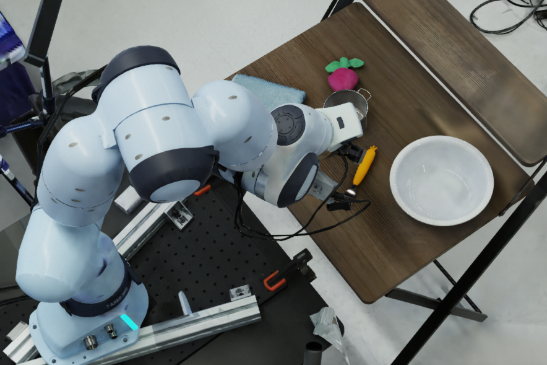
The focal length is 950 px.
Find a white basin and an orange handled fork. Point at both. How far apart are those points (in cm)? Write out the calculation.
White basin: at (432, 186), depth ~ 199.4 cm
Orange handled fork: at (351, 195), depth ~ 199.6 cm
Gap in the image plane ~ 17.1 cm
Depth gap = 199.6 - 199.4 = 0.2 cm
Total distance = sqrt(gap in the image plane**2 + depth gap**2) = sqrt(17.1**2 + 0.2**2) = 17.1 cm
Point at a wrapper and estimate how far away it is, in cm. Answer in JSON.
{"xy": [328, 331], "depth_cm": 179.1}
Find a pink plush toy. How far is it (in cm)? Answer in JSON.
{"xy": [343, 77], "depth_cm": 209.9}
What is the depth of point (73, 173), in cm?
126.1
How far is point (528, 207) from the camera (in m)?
1.986
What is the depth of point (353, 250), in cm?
193.4
